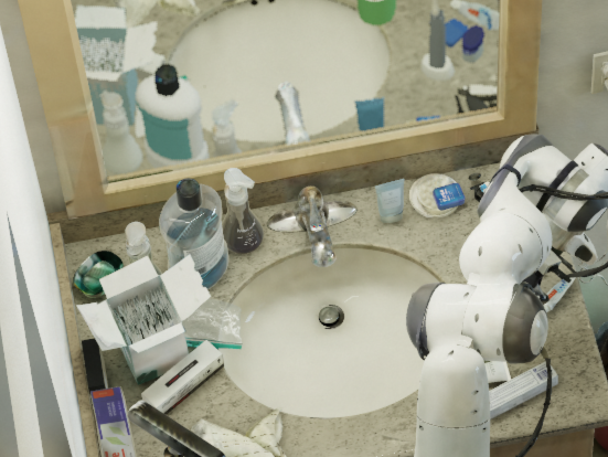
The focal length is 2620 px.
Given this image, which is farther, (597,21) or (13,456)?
(597,21)

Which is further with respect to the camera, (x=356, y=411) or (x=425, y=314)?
(x=356, y=411)

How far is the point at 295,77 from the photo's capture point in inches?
175.31

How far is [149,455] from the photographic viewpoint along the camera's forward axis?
4476mm

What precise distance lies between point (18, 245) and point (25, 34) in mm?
800

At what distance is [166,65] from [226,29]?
0.128 m

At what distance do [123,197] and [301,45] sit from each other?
471 mm

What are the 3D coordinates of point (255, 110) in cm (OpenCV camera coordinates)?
(-8.4, -20.3, 451.2)

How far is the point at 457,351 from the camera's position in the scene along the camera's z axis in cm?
388.9

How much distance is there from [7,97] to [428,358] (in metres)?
0.748

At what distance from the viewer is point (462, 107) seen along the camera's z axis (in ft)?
15.157

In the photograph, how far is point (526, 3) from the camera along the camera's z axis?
4.377m

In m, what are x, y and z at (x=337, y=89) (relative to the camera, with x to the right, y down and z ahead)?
(0.057, -0.238, 4.505)

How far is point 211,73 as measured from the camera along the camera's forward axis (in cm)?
439.8

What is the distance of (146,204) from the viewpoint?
4657 mm

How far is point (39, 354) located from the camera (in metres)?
3.649

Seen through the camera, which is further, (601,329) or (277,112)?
(601,329)

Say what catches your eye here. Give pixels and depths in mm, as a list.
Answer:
- pump bottle (241,223): 4630 mm
